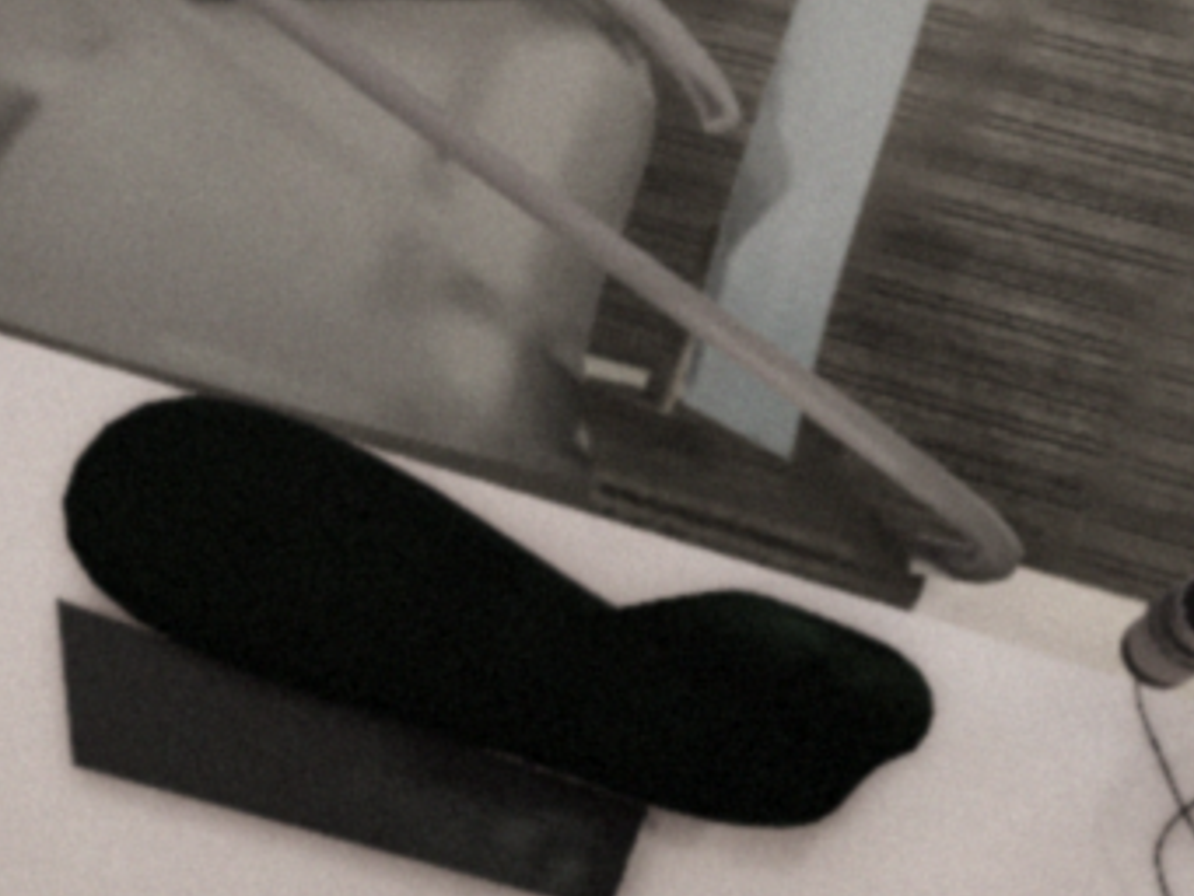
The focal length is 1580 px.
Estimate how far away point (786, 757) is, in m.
1.20
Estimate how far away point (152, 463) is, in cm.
132.0
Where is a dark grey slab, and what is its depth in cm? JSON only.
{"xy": [449, 806], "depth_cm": 124.6}
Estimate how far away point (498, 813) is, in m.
1.24
